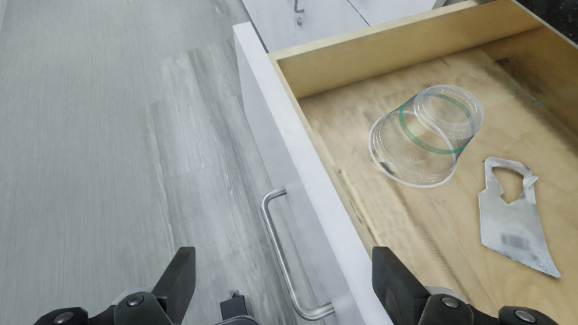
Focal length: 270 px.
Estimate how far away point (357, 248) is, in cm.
16.3
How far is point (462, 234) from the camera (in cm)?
26.1
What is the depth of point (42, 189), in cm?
102.7
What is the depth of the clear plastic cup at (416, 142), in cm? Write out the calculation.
Actual size: about 10.9 cm
Opposite edges: (394, 180), (450, 85)
Size in the image = sqrt((450 - 394)^2 + (180 - 85)^2) = 110 px
Distance = focal length * actual size / size in the image = 270 * 10.9 / 110 = 26.8 cm
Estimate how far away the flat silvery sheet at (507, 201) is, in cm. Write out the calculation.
Actual size: about 10.4 cm
Opposite edges: (498, 158), (521, 263)
Size in the image = sqrt((521 - 498)^2 + (263 - 158)^2) = 107 px
Distance = focal length * actual size / size in the image = 270 * 10.4 / 107 = 26.2 cm
